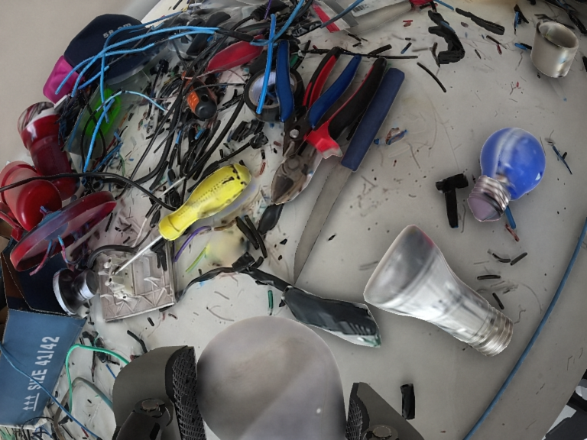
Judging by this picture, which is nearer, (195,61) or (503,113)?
(503,113)

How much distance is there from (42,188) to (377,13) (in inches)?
14.51

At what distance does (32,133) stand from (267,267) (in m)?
0.360

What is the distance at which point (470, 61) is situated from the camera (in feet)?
0.670

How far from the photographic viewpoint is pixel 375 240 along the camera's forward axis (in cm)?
19.9

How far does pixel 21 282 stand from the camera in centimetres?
21.7

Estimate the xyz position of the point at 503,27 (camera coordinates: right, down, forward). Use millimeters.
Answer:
(212, -195, 195)

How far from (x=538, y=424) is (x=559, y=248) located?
13.1cm

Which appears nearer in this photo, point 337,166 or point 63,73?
point 337,166

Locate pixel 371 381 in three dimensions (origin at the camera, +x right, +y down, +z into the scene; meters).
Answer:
(0.054, 0.111, 0.175)

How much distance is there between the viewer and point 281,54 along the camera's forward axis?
0.234m

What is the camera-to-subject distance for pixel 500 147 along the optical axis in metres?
0.148

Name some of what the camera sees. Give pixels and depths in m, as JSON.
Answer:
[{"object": "blue light bulb", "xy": [515, 161], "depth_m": 0.141}, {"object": "yellow screwdriver", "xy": [228, 183], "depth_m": 0.225}, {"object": "knife", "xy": [368, 132], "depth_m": 0.211}, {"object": "reflector light bulb", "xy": [424, 280], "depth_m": 0.138}, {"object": "red lamp fixture", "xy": [53, 236], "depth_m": 0.204}]

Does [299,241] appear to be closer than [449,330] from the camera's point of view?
No

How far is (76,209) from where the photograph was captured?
200mm

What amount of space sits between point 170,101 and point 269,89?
14.0 cm

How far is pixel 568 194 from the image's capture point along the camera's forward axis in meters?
0.152

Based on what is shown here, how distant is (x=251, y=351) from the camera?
0.299ft
